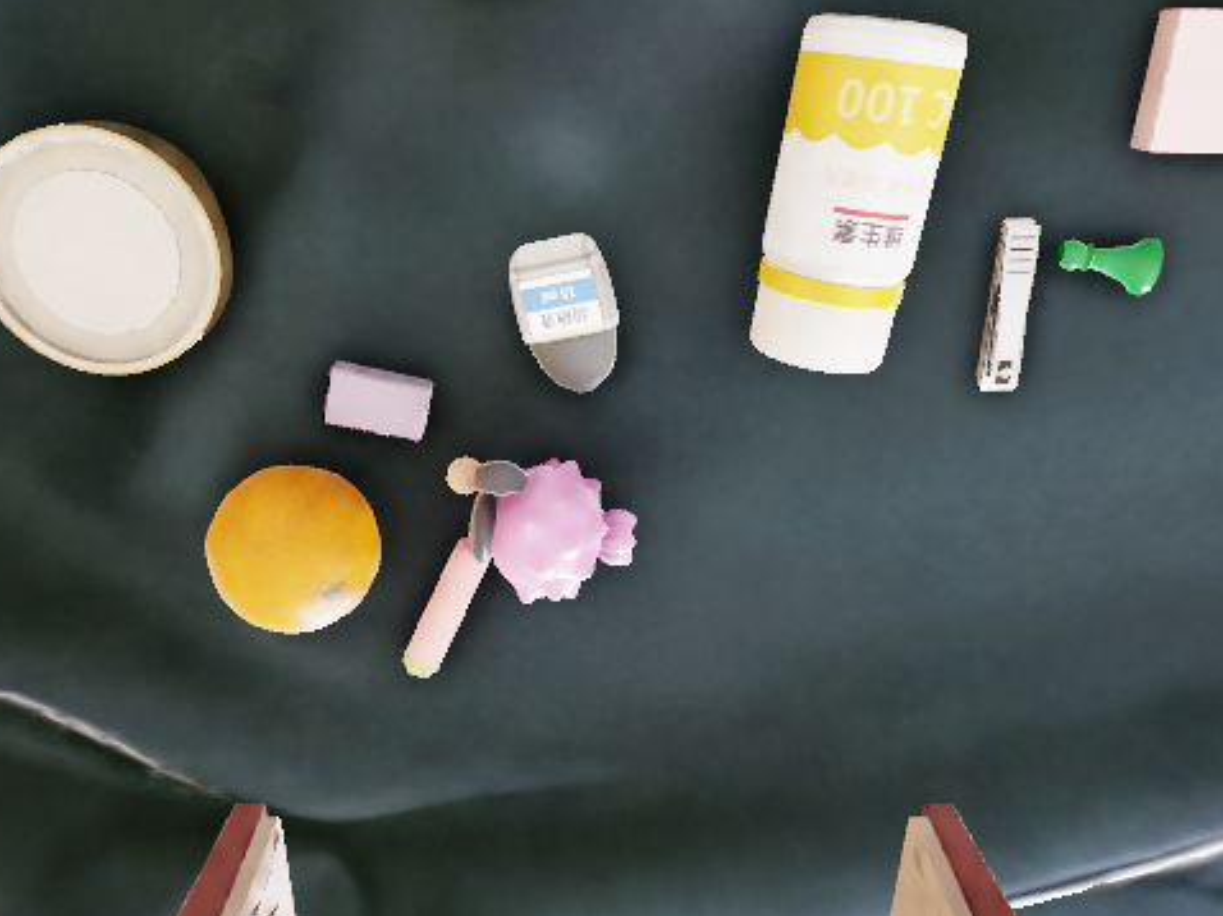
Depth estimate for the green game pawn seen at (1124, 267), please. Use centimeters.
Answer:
about 27.7 cm
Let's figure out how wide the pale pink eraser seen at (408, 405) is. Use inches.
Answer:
about 0.8 in
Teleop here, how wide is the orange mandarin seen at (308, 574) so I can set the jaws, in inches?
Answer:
about 2.1 in
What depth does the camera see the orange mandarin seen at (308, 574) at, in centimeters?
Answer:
about 27.8 cm
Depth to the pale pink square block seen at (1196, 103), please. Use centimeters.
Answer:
about 26.2 cm
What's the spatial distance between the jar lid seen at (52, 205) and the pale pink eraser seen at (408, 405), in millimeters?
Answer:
about 116 mm
